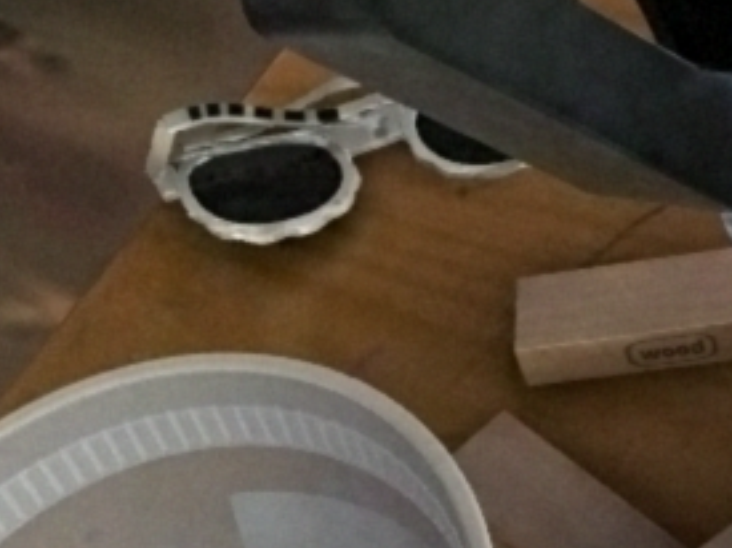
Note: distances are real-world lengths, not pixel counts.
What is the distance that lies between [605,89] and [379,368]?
32.1 cm

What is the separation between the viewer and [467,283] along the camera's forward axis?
52.8 centimetres

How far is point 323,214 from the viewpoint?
0.55m

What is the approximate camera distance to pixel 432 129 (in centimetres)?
56.7

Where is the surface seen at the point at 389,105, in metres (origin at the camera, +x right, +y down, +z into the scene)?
(0.007, -0.049, 0.576)

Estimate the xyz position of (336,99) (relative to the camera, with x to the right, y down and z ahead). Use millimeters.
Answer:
(-9, -52, 593)

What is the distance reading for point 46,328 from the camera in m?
1.96

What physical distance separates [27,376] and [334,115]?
0.363 ft

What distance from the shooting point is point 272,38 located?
0.672 feet

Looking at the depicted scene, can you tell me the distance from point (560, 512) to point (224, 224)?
140mm

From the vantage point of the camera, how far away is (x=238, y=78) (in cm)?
213.2

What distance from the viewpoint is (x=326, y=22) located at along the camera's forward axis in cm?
19.4

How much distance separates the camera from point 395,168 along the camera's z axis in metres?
0.56

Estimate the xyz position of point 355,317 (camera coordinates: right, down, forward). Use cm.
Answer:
(-0.3, 1.2, 53.2)

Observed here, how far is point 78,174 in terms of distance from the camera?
210.5 centimetres
